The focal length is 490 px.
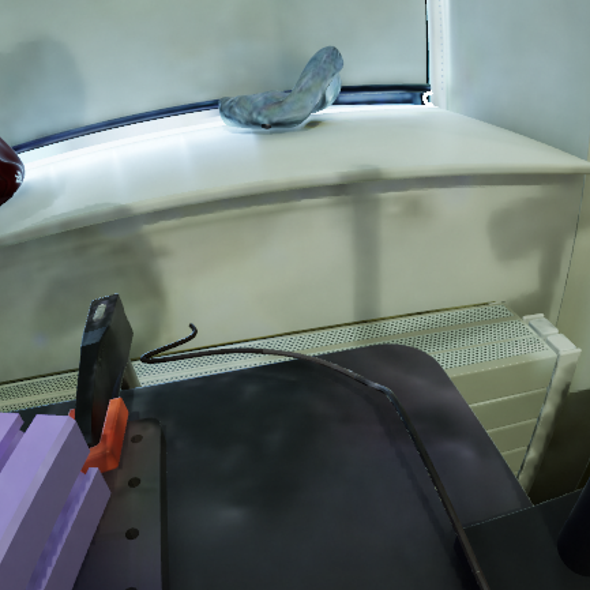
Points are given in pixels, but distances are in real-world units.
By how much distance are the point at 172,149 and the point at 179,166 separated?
0.129 meters

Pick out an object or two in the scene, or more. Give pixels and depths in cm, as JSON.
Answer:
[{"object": "grey cloth", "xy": [273, 104], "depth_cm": 64.4}]

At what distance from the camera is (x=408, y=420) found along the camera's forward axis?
0.176m

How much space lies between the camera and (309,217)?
0.494 meters

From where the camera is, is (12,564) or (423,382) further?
(423,382)

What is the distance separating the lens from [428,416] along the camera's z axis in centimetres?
21.6

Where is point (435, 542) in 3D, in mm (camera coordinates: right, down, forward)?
(52, 87, 157)

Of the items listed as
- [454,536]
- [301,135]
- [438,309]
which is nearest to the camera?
[454,536]

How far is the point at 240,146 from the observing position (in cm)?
61.2

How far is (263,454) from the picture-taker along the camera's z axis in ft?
0.663

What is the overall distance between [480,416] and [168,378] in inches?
13.16

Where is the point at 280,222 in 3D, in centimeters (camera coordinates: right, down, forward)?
(-1.4, -7.2, 49.0)

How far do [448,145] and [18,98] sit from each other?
0.653m

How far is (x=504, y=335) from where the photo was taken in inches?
20.30

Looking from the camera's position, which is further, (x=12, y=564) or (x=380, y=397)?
(x=380, y=397)

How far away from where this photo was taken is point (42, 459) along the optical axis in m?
0.132

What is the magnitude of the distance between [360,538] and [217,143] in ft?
1.912

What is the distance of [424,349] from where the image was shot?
501 mm
